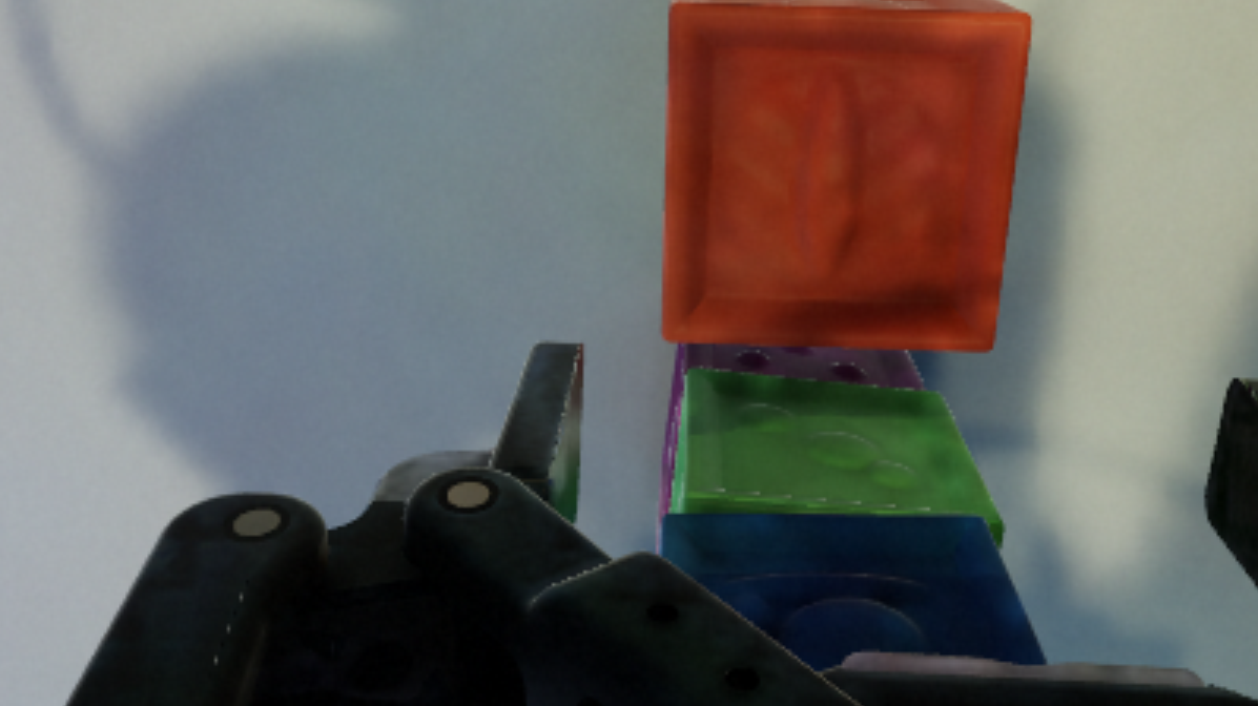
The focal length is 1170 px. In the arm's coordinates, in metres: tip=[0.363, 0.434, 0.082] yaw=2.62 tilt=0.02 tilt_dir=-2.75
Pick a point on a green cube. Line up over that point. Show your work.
Green cube: at (723, 442)
Spot straight below the gripper: (870, 341)
Gap right in the image ≈ -0.021 m
Gap up in the image ≈ -0.032 m
Image right, in the arm's axes = (cos(yaw), sin(yaw)) = (cos(2.62), sin(2.62)) = (-0.867, 0.498)
Image up, in the arm's axes = (-sin(yaw), cos(yaw)) = (-0.498, -0.867)
Move = gap right * image right + gap up * image up = -0.021 * (-0.867, 0.498) + (-0.032) * (-0.498, -0.867) = (0.034, 0.017) m
Target = tip + move = (0.363, 0.434) + (0.034, 0.017) = (0.397, 0.451) m
Length of the move = sqrt(0.034^2 + 0.017^2) = 0.038 m
Lined up before moving (within 0.02 m)? 0.038 >= 0.02, so no
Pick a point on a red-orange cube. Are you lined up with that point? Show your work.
Red-orange cube: at (799, 105)
Spot straight below the gripper: (870, 341)
Gap right in the image ≈ -0.013 m
Gap up in the image ≈ 0.037 m
Image right, in the arm's axes = (cos(yaw), sin(yaw)) = (cos(2.62), sin(2.62)) = (-0.867, 0.498)
Image up, in the arm's axes = (-sin(yaw), cos(yaw)) = (-0.498, -0.867)
Move = gap right * image right + gap up * image up = -0.013 * (-0.867, 0.498) + 0.037 * (-0.498, -0.867) = (-0.007, -0.039) m
Target = tip + move = (0.363, 0.434) + (-0.007, -0.039) = (0.356, 0.395) m
Length of the move = sqrt((-0.007)^2 + (-0.039)^2) = 0.040 m
Lined up (within 0.02 m)? 0.040 >= 0.02, so no
